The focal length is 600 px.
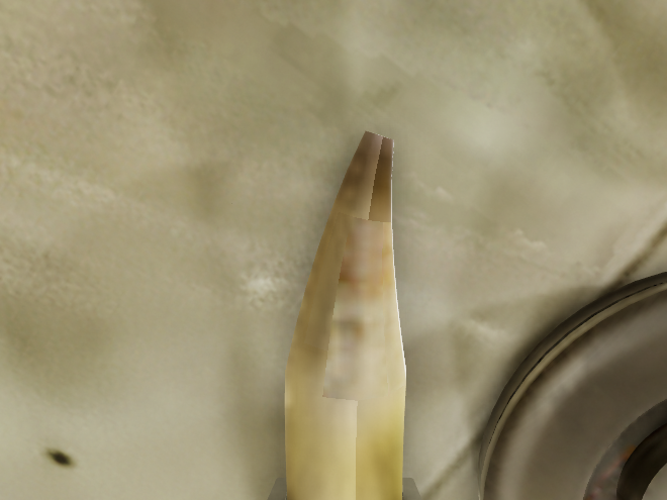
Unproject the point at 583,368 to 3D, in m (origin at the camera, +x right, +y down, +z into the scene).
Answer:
(0.072, 0.034, 0.169)

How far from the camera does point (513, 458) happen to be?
0.582ft

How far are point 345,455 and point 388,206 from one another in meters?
0.065

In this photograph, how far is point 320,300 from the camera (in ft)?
0.497

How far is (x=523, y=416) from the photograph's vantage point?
0.575 ft

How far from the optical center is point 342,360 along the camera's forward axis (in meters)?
0.149

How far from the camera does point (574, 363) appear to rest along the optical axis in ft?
0.559

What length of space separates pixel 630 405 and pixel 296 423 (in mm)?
96

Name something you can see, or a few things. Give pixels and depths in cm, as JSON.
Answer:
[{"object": "yellow banana", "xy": [338, 434], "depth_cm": 15.2}]

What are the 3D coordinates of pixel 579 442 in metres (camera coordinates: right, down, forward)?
(0.072, 0.057, 0.173)

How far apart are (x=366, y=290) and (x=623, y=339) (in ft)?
0.254

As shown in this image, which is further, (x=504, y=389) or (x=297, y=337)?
(x=504, y=389)

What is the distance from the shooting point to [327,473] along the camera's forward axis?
155 millimetres

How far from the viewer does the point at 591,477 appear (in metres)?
0.184

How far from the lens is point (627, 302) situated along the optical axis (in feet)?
0.558

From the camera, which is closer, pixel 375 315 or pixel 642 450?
pixel 375 315

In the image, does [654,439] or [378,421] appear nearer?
[378,421]

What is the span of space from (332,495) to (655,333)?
100 mm
